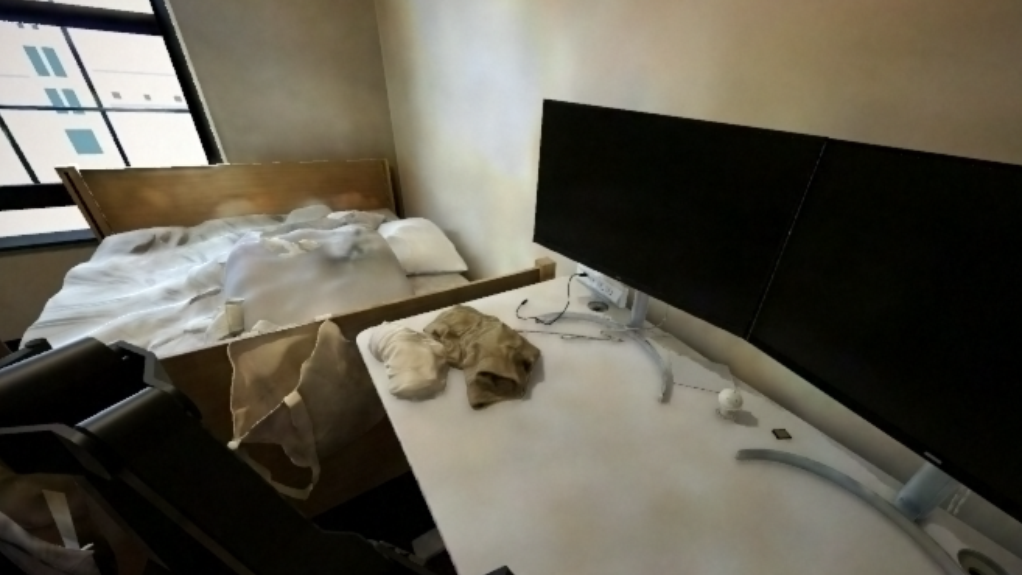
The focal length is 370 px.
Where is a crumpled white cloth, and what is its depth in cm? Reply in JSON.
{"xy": [425, 375], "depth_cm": 78.7}
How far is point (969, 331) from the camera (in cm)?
44.9
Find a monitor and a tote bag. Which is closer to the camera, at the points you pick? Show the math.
Monitor: pixel (965, 370), depth ≈ 45.7 cm
Tote bag: pixel (291, 375), depth ≈ 95.8 cm
Comparison: 45.7 < 95.8
Closer: monitor
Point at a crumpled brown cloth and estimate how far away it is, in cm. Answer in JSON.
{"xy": [492, 342], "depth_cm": 82.2}
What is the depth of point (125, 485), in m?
0.30
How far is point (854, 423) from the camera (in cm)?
76.5
